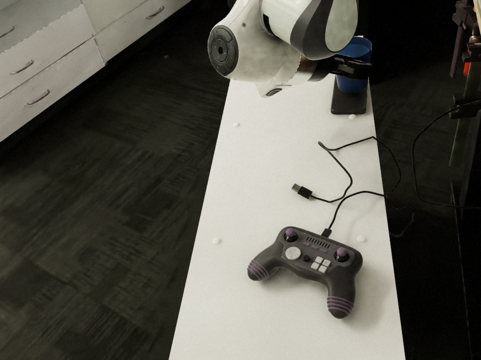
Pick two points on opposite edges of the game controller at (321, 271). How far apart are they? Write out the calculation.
Physical size: about 13.2 cm
Edges: (267, 247), (355, 287)
Size in the image = sqrt((355 - 267)^2 + (287 - 247)^2) = 97 px
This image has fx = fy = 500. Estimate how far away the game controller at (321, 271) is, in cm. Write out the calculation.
Distance = focal length * physical size / size in the image = 500 * 13.2 / 97 = 68.0 cm
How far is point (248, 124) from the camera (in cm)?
98.0
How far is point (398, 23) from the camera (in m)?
2.23
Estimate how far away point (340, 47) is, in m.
0.66
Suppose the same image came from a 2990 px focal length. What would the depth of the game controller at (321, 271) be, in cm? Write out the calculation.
Distance = focal length * physical size / size in the image = 2990 * 13.2 / 97 = 406.9 cm
